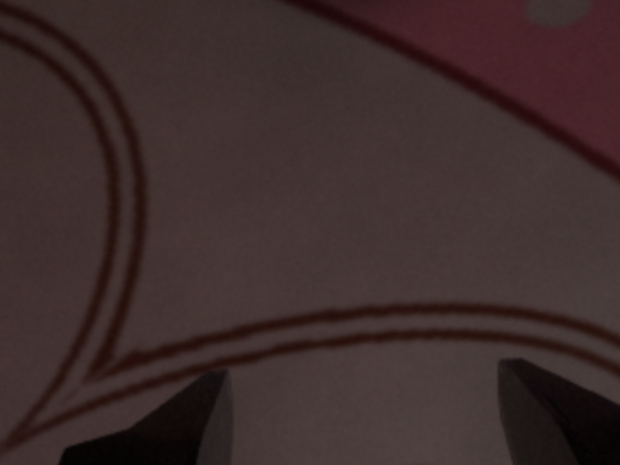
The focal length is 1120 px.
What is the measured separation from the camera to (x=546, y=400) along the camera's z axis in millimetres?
111

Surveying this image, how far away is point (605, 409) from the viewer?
0.11 m

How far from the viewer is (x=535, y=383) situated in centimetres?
11.9

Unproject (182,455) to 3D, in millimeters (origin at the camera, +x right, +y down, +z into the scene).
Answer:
(-11, 20, 99)

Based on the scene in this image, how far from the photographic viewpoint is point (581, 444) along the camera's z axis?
0.319ft

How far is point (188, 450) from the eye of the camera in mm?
99

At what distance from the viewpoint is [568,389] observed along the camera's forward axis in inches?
4.53

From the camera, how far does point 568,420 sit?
0.337 feet

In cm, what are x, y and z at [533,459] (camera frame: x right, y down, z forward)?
(2.3, 2.3, 11.4)

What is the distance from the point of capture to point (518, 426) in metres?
0.12

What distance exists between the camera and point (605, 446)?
97 millimetres
